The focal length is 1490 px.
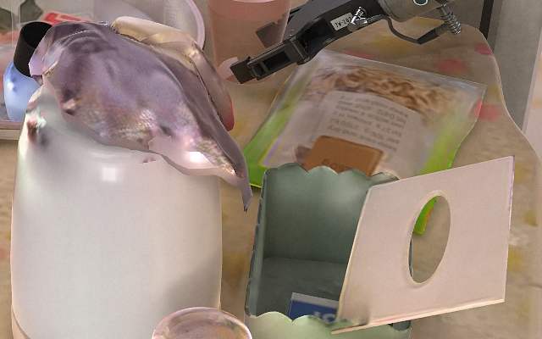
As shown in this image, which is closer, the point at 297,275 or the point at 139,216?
the point at 139,216

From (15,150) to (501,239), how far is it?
0.45 meters

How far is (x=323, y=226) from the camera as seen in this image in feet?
3.64

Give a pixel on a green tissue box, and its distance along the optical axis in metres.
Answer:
(378, 216), 1.042 metres

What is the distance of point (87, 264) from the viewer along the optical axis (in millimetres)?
944

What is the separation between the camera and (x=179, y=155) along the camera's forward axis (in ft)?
3.03

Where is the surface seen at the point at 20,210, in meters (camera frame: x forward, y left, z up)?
(0.963, 0.162, -0.027)

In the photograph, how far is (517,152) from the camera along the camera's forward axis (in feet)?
4.17

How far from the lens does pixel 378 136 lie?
1.25m

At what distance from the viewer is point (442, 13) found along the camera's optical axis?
1.22 metres

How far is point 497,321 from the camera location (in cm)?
108.9

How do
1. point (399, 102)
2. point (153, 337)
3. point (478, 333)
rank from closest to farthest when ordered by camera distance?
1. point (153, 337)
2. point (478, 333)
3. point (399, 102)

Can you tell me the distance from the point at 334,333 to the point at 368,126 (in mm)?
336

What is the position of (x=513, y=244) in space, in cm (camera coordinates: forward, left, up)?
(116.5, -19.0, -5.9)

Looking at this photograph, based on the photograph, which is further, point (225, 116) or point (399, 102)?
point (399, 102)

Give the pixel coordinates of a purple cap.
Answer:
(118,83)

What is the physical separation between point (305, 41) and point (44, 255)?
1.240 ft

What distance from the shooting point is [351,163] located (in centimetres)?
122.1

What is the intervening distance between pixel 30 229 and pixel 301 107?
0.38 metres
